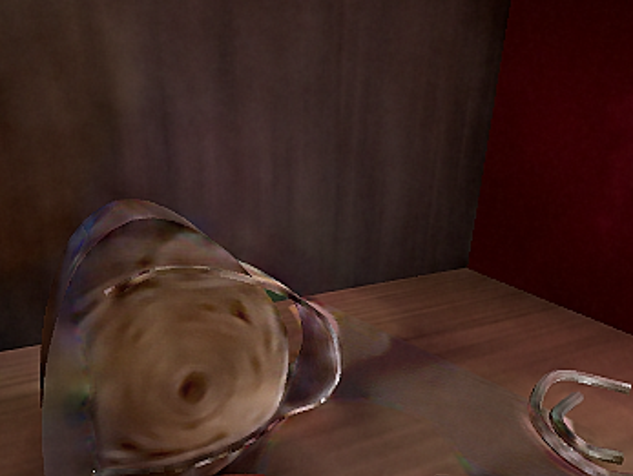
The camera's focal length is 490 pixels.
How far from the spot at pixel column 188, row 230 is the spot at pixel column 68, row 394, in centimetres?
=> It comes to 6.6 centimetres.
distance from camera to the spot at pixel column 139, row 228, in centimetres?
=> 14.6 centimetres, roughly.
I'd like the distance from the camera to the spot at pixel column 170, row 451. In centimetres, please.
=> 16.9 centimetres from the camera.
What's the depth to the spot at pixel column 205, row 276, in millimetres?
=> Its depth is about 161 millimetres.
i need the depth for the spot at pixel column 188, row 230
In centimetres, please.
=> Around 15.4 centimetres.
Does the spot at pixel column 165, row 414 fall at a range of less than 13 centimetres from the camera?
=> no
